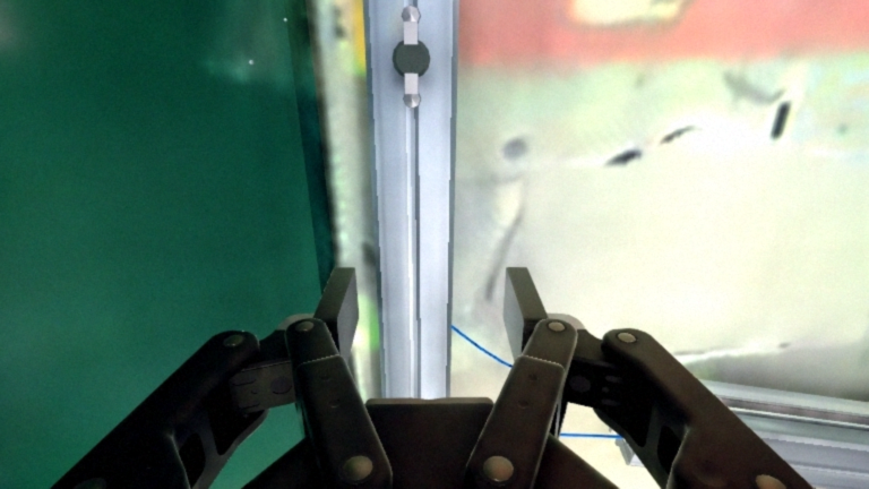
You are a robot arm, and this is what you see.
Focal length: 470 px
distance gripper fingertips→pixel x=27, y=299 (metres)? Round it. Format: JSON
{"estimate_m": 0.20}
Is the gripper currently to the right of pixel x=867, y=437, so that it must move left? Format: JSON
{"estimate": false}
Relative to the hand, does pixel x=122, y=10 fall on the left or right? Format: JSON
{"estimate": "left"}
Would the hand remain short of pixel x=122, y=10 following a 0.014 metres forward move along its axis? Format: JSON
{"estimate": true}
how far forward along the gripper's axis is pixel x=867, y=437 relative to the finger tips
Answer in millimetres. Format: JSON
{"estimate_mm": 7}
